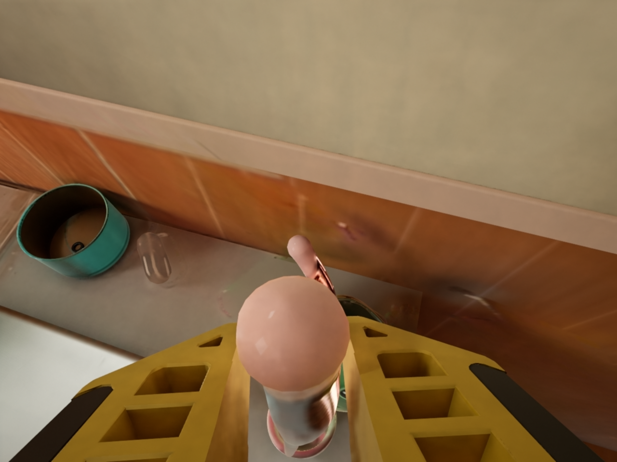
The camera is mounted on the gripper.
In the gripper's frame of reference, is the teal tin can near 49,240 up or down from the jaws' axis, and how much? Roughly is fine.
12cm down
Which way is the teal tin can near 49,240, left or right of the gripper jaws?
left
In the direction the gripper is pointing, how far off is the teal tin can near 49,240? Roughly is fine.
25cm
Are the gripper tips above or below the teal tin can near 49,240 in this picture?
below
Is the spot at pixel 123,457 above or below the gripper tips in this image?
below
